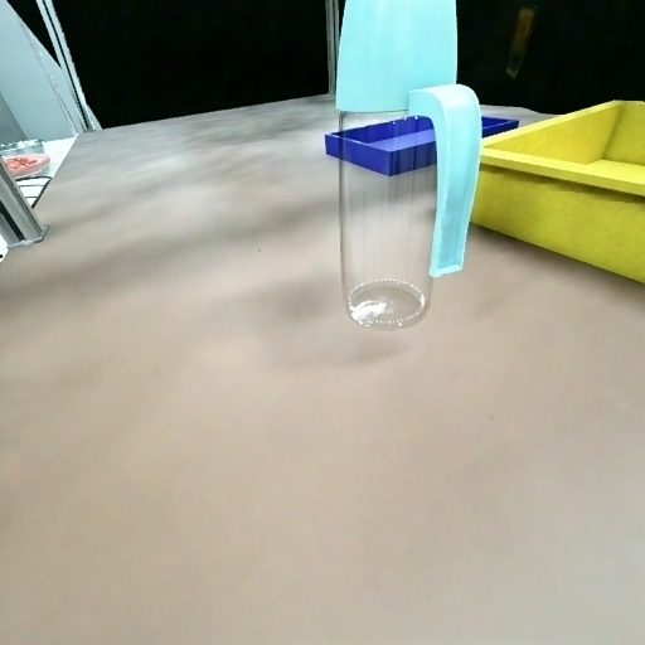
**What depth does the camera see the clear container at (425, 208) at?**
0.206m

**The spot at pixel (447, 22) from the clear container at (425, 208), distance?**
0.086m

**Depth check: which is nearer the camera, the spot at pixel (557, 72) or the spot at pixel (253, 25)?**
the spot at pixel (557, 72)

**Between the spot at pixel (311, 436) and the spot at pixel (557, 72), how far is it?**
1.060m

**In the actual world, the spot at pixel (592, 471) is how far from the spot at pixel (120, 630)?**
0.229m

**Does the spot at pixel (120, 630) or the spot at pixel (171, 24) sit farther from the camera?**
the spot at pixel (171, 24)

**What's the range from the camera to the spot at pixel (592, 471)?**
0.171m

